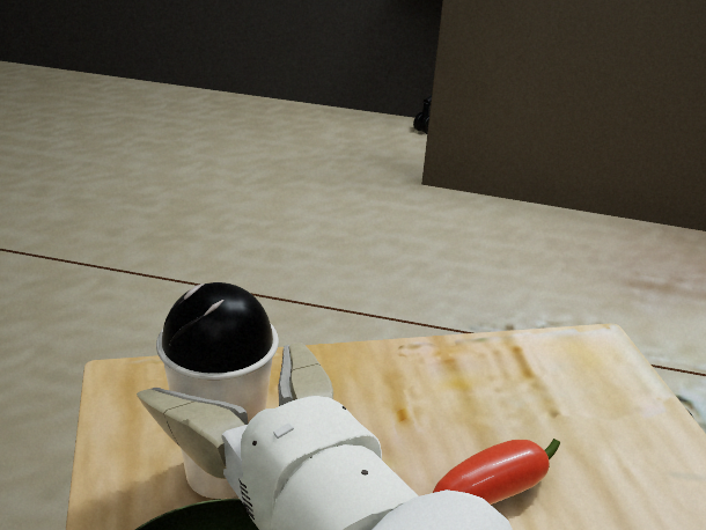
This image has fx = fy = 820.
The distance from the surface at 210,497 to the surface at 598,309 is 133 cm.
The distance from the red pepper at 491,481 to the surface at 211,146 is 195 cm.
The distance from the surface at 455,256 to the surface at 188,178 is 78 cm.
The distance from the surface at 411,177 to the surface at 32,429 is 132 cm.
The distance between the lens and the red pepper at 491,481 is 68 cm.
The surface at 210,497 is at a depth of 70 cm.
